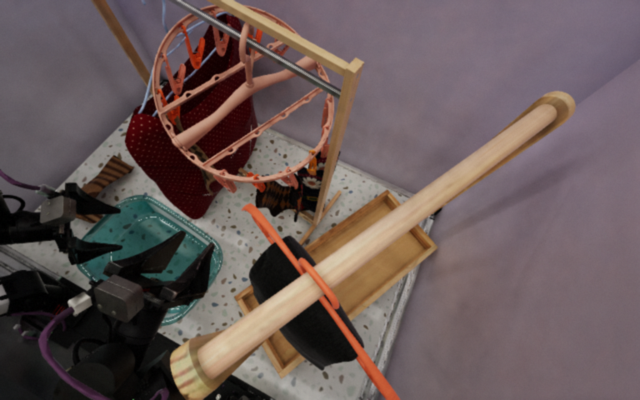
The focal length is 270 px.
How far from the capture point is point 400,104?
2.146 ft

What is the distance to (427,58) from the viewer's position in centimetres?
53.1

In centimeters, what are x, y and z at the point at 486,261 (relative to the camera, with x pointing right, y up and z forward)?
(33.4, -12.3, 53.8)

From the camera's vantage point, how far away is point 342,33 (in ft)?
1.860

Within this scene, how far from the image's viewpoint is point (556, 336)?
0.329 metres

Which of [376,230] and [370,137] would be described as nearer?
[376,230]

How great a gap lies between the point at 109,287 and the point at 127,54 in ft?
2.079

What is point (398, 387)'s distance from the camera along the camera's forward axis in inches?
25.66

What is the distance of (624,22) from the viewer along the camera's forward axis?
0.368 meters

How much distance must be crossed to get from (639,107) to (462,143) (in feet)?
1.047

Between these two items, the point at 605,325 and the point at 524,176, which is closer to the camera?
the point at 605,325

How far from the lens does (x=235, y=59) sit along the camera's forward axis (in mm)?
654

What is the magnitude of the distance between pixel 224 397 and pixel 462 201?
82.0 cm

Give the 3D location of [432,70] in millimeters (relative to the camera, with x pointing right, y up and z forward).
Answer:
(228, 264, 547)

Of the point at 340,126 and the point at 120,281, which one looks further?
the point at 340,126

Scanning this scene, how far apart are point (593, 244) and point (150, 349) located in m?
0.934

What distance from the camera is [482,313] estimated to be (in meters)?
0.477
